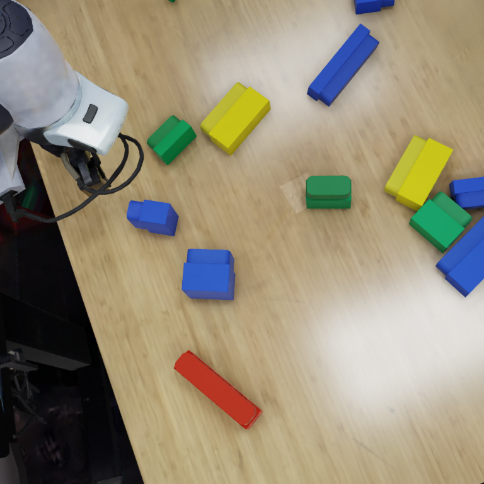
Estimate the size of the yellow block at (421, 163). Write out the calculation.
Actual size ≈ 10.0 cm
Edge pixels: (400, 202), (434, 140)
Size in the image = sqrt((434 - 400)^2 + (202 - 140)^2) = 71 px
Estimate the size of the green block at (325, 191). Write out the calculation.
Actual size ≈ 6.2 cm
Edge pixels: (306, 191), (351, 191)
Size in the image = 351 - 306 = 45 px
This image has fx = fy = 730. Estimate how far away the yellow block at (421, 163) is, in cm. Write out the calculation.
Distance = focal length * actual size / size in the image = 730 * 10.0 / 71 = 102.8 cm
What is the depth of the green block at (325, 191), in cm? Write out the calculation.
Distance = focal length * actual size / size in the image = 730 * 6.2 / 45 = 100.6 cm
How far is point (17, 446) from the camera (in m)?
1.023
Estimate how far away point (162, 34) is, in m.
1.158
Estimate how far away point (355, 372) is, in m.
0.994
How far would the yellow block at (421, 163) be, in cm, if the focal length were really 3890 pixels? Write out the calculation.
Distance = focal length * actual size / size in the image = 3890 * 10.0 / 71 = 547.9 cm
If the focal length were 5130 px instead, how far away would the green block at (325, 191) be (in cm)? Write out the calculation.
Distance = focal length * actual size / size in the image = 5130 * 6.2 / 45 = 706.8 cm
